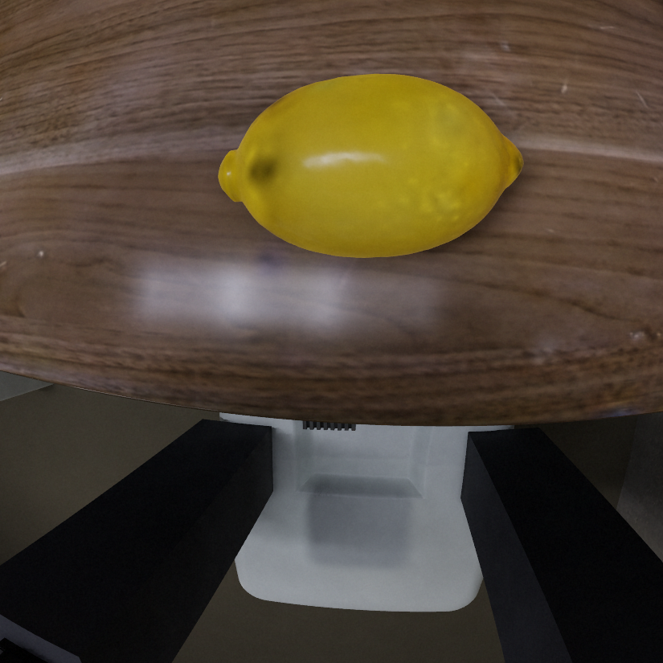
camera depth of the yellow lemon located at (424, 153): 10.0 centimetres.
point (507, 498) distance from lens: 50.5 centimetres.
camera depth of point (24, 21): 16.5 centimetres.
